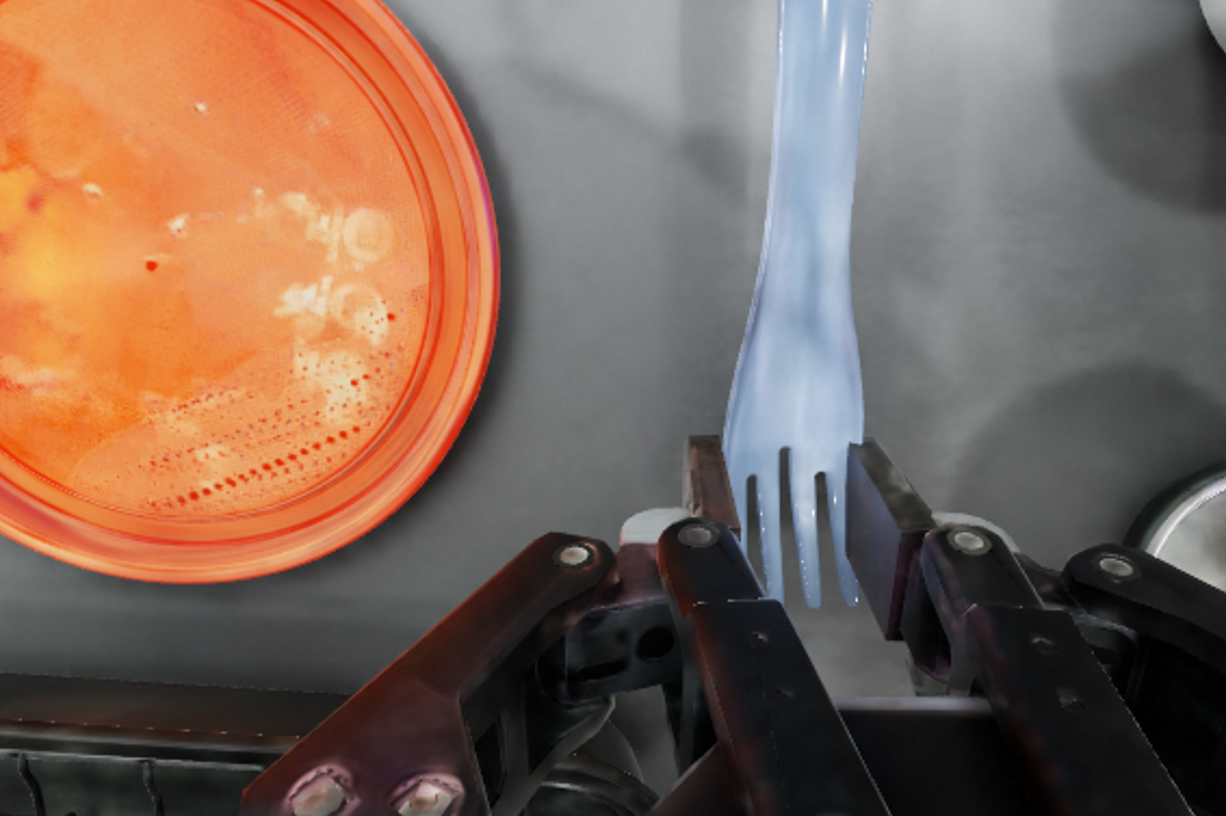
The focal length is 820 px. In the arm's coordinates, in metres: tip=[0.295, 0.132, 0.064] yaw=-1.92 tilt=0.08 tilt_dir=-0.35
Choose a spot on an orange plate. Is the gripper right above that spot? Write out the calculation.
Orange plate: at (141, 107)
Spot straight below the gripper: (750, 424)
Offset right in the picture ≈ -0.140 m
Offset up in the picture ≈ 0.074 m
Picture right, in the arm's axes = (cos(yaw), sin(yaw)) = (cos(-1.92), sin(-1.92)) = (-0.342, -0.940)
Picture up, in the arm's axes = (-sin(yaw), cos(yaw)) = (0.940, -0.342)
Move = offset right × picture right + offset up × picture up = -0.140 × (-0.342, -0.940) + 0.074 × (0.940, -0.342) = (0.117, 0.106) m
Goal = tip + move = (0.295, 0.132) + (0.117, 0.106) = (0.412, 0.238) m
Length of the move = √(0.117² + 0.106²) = 0.158 m
Lined up (within 0.02 m)? 0.158 ≥ 0.02, so no
